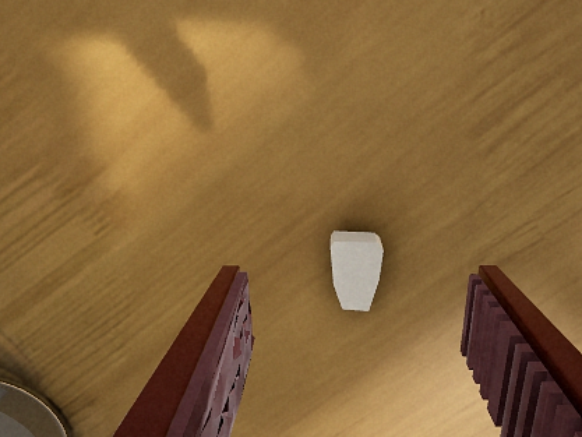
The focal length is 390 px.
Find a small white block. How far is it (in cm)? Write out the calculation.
Position in the image: (353, 291)
Endpoints: (354, 309), (357, 231)
Apparent size = √((357 - 354)² + (309 - 231)²) = 78 px
True size ≈ 3.3 cm
Depth = focal length · true size / apparent size = 390 · 3.3 / 78 = 16.5 cm
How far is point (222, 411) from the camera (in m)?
0.065
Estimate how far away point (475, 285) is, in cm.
8.3
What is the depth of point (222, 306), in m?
0.072
